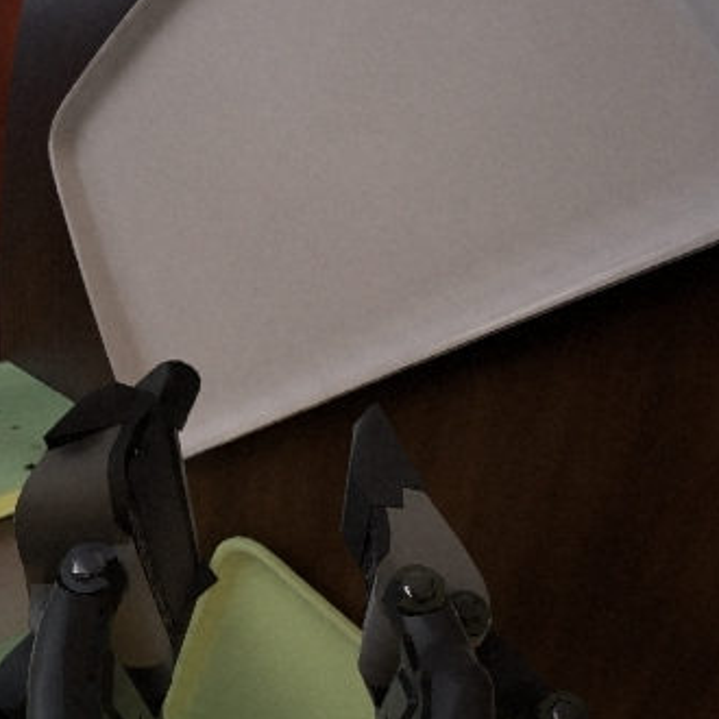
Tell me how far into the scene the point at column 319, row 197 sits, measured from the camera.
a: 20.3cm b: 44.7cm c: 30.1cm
a

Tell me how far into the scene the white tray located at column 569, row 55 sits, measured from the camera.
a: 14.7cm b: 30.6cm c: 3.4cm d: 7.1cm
a

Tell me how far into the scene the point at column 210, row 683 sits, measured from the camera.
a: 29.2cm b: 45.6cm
a

